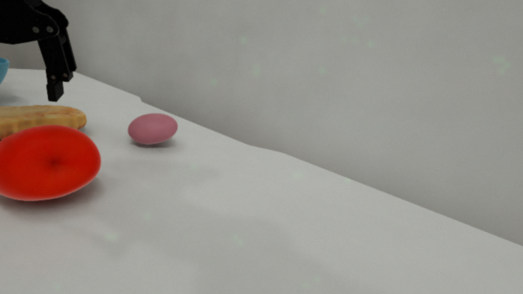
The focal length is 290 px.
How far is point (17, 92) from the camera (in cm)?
58.2
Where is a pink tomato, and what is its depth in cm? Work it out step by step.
Position in the image: (160, 127)
Edges: (127, 129), (177, 129)
Apparent size = 177 − 127 = 50 px
Real size ≈ 6.7 cm
Depth = focal length × real size ÷ apparent size = 290 × 6.7 ÷ 50 = 38.9 cm
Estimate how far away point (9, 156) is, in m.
0.209
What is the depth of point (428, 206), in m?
0.363
